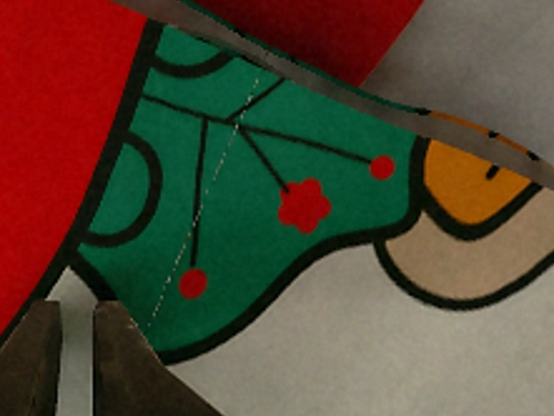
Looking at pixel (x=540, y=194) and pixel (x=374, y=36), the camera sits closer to pixel (x=540, y=194).
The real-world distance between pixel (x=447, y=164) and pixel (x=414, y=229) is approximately 1.4 cm.
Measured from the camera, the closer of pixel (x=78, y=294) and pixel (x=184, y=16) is pixel (x=78, y=294).
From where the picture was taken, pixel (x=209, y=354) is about 15.6 cm away.
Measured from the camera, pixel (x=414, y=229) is 16.2 cm away.
